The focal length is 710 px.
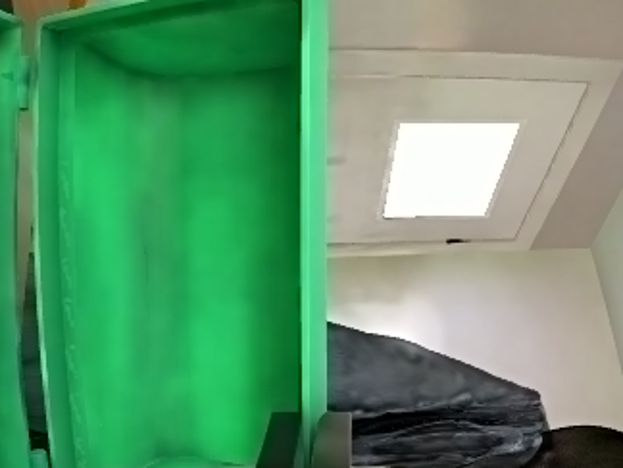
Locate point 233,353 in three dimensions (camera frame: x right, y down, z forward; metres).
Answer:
(-0.022, 0.033, 0.195)

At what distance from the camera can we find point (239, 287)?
0.633 feet

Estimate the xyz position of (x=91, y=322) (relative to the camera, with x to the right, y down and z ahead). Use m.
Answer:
(-0.060, 0.023, 0.186)

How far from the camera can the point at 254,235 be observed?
0.190m

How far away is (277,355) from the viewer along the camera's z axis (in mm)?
189

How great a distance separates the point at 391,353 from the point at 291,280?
0.565 m

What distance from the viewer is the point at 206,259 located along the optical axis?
0.196m

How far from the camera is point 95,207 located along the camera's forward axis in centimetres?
18.7

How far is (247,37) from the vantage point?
172 millimetres

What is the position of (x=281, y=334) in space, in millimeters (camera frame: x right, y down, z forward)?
(-8, 27, 189)

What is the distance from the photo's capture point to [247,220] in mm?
191

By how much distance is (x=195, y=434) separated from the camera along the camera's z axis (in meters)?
0.201

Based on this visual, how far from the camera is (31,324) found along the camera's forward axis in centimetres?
62.4
